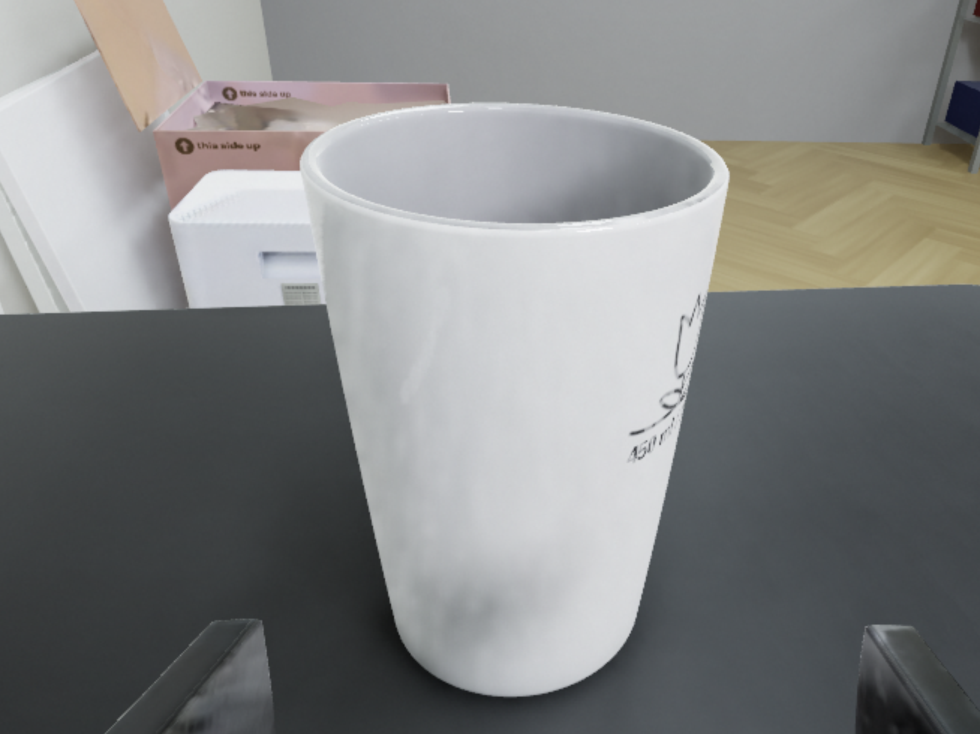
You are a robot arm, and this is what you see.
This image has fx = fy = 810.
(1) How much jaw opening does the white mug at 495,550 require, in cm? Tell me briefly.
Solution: The white mug at 495,550 is roughly 7.3 centimetres across.
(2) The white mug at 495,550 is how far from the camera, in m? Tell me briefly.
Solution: The white mug at 495,550 has a depth from the camera of 0.170 metres.
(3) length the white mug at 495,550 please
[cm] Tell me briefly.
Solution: Judging from the image, the white mug at 495,550 is about 14.1 centimetres long.
